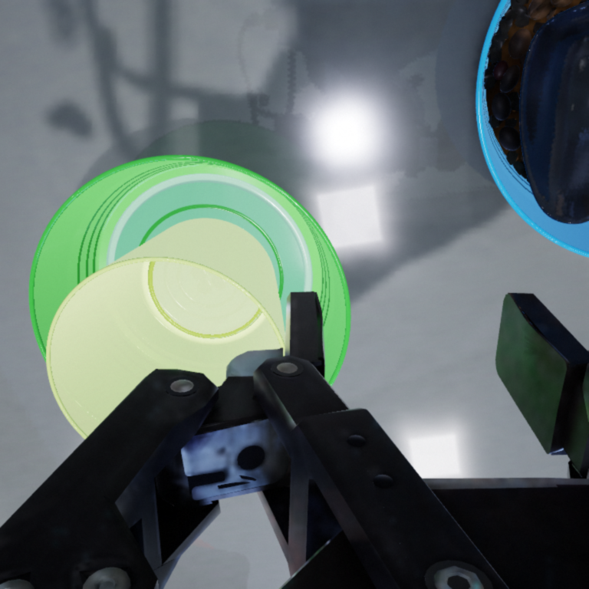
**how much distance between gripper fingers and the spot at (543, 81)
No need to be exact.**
12 cm

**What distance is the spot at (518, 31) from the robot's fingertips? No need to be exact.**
14 cm

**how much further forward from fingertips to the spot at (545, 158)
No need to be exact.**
9 cm

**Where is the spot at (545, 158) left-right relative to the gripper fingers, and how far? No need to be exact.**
6 cm to the right

